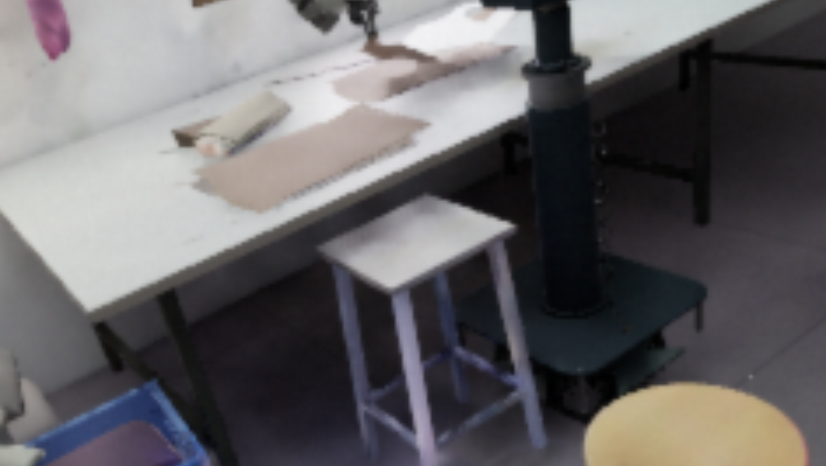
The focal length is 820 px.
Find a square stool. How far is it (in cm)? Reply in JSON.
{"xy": [428, 236], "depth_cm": 184.6}
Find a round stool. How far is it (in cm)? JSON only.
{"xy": [684, 446], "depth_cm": 121.0}
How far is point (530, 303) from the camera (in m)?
2.275
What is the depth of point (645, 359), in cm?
215.3
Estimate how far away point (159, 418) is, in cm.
209.8
